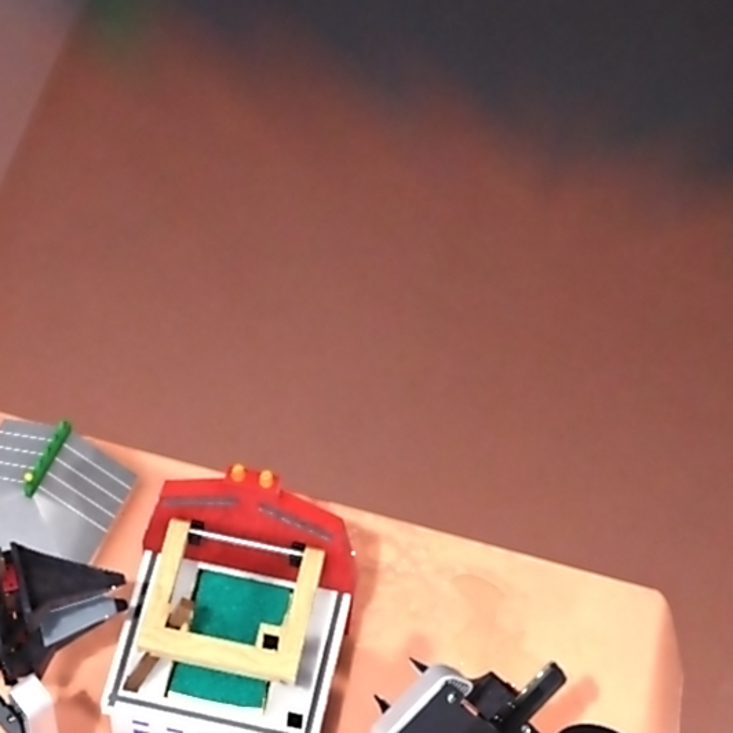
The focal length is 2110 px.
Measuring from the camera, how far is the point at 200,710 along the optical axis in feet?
5.02

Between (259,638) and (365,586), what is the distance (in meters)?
0.20

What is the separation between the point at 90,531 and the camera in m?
1.66

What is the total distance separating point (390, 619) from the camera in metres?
1.66

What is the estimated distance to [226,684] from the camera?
1528 mm

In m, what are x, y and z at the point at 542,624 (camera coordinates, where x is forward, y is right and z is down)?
(1.666, 0.139, 0.204)

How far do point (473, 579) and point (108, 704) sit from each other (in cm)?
32.2

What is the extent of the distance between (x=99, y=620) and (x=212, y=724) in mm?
112

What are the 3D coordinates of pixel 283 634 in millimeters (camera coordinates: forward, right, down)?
(1489, -59, 190)

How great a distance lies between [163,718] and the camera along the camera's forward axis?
1.53m

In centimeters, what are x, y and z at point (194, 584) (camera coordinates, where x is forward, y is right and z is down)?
(158.9, -13.0, 16.5)

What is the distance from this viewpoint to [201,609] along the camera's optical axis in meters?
1.56

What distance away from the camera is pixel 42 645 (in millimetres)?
1503

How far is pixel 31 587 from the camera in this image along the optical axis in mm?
1471

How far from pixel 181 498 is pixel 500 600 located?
1.003 ft

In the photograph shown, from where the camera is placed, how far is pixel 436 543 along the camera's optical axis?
1697 mm
